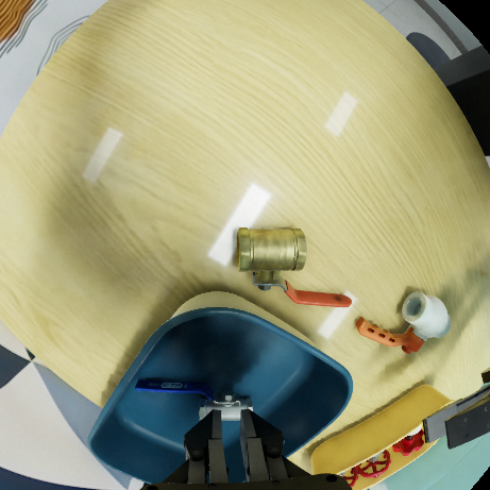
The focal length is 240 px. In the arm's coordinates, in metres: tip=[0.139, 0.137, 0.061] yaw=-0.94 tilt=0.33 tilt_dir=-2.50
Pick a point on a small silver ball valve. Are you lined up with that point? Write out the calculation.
Small silver ball valve: at (227, 409)
Where the gripper would land: (227, 373)
Gap right in the picture ~ 0.001 m
Gap up in the picture ~ -0.031 m
Picture right, in the arm's axes = (cos(yaw), sin(yaw)) = (cos(-0.94), sin(-0.94)) = (0.590, -0.808)
Picture up, in the arm's axes = (-sin(yaw), cos(yaw)) = (0.808, 0.590)
Move = gap right * picture right + gap up * picture up = 0.001 * (0.590, -0.808) + (-0.031) * (0.808, 0.590) = (-0.024, -0.019) m
Goal = tip + move = (0.139, 0.137) + (-0.024, -0.019) = (0.115, 0.118) m
Length of the move = sqrt((-0.024)**2 + (-0.019)**2) = 0.031 m
Lined up (within 0.02 m)? 0.031 >= 0.02, so no
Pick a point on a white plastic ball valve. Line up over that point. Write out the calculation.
White plastic ball valve: at (426, 309)
Where the gripper would land: (227, 373)
Gap right in the picture ~ 0.190 m
Gap up in the picture ~ 0.070 m
Picture right, in the arm's axes = (cos(yaw), sin(yaw)) = (cos(-0.94), sin(-0.94)) = (0.590, -0.808)
Picture up, in the arm's axes = (-sin(yaw), cos(yaw)) = (0.808, 0.590)
Move = gap right * picture right + gap up * picture up = 0.190 * (0.590, -0.808) + 0.070 * (0.808, 0.590) = (0.169, -0.112) m
Goal = tip + move = (0.139, 0.137) + (0.169, -0.112) = (0.308, 0.025) m
Length of the move = sqrt(0.169**2 + (-0.112)**2) = 0.203 m
Lined up to begin with (within 0.02 m)? 0.203 >= 0.02, so no
